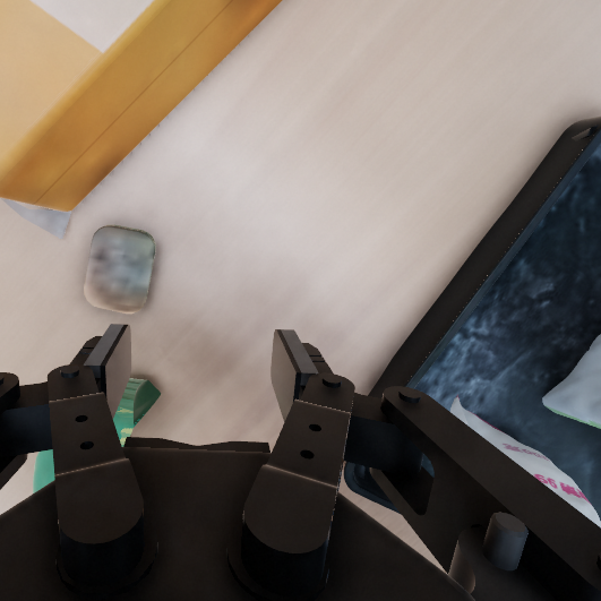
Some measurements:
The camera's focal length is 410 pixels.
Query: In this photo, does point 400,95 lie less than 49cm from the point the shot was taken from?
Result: yes
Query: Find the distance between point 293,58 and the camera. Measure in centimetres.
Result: approx. 24.0cm
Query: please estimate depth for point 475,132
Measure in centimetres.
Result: approx. 28.5cm
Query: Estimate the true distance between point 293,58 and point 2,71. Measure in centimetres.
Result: approx. 15.7cm
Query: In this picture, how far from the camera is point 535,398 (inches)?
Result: approx. 13.8in
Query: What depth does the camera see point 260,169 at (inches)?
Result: approx. 9.9in
